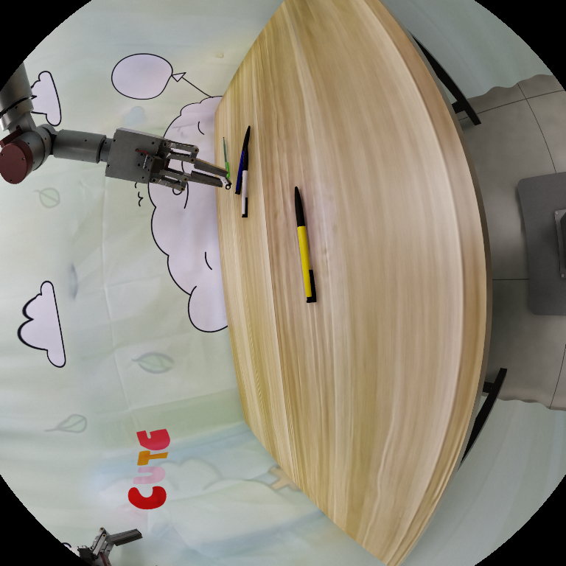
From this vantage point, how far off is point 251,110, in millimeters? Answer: approx. 369 mm
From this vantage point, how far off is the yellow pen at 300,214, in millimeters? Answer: approx. 268 mm
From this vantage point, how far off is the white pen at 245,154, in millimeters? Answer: approx. 391 mm
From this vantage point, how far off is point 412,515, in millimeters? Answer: approx. 140 mm
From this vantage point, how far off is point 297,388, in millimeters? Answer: approx. 334 mm
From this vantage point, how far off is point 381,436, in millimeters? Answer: approx. 193 mm
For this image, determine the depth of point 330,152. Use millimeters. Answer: approx. 218 mm
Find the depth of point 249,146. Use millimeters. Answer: approx. 391 mm
